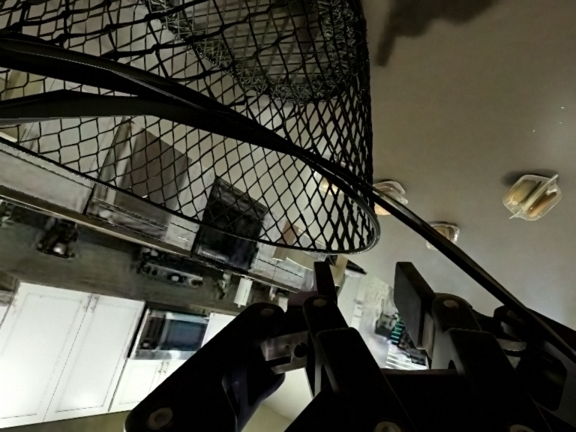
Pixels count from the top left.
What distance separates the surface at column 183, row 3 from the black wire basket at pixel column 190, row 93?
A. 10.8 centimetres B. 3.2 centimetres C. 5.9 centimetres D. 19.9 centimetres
B.
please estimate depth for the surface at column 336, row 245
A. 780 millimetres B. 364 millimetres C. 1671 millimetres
A.
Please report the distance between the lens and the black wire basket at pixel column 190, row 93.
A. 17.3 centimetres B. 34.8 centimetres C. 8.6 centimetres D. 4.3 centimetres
C.
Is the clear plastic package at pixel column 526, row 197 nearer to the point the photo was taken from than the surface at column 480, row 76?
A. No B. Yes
A.
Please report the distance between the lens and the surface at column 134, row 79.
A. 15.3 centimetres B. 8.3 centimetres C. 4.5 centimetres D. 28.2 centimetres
B.
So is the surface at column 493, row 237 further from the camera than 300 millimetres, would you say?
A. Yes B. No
A.
